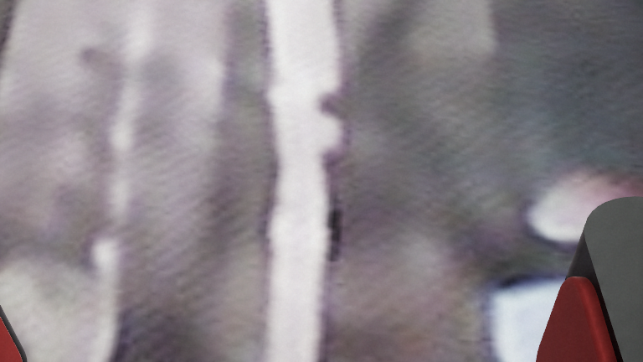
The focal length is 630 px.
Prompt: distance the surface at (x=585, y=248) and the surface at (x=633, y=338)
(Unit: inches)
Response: Around 0.7 inches.

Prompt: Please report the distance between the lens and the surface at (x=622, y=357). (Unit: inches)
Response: Around 3.5 inches.

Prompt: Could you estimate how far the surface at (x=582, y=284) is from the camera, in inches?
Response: Around 4.0 inches.

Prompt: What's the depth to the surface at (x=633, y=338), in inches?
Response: Around 3.6 inches.

